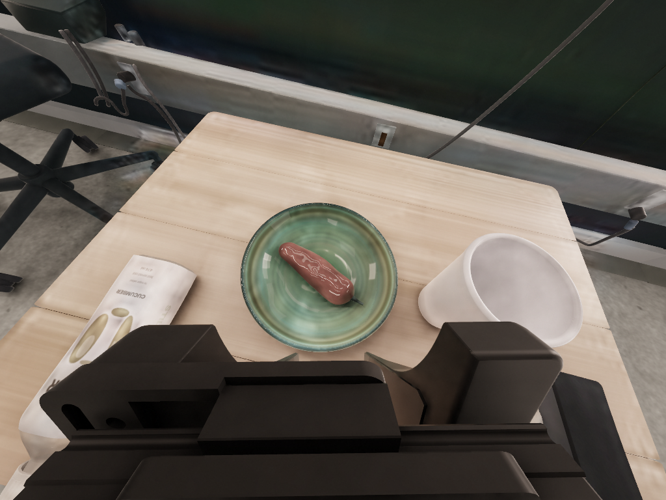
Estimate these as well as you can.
### please estimate depth for the chair @ (41, 174)
In centimeters, please. Tell me briefly.
Looks like 66.0 cm.

### How far into the scene is point (575, 474), counting from the camera (centimeters)? Answer in a sentence.
I'd say 2.8 cm.

### Of the two, point (23, 87) and the red pepper @ (320, 280), which is closest to the camera? Tell me briefly.
Should be the red pepper @ (320, 280).

### Range to point (539, 249) (centimeters)? Tell me briefly.
Around 18.9 cm.

### What's the range from the camera to point (272, 273) (centimeters)? Answer in a sentence.
Its depth is about 27.3 cm.

### From the camera's point of view, is point (515, 242) more than 9 cm away?
yes

### Say how far the chair @ (41, 174) is from the red pepper @ (320, 280). In centimeters, please. Tell me briefly.
Somewhere around 110.5 cm.

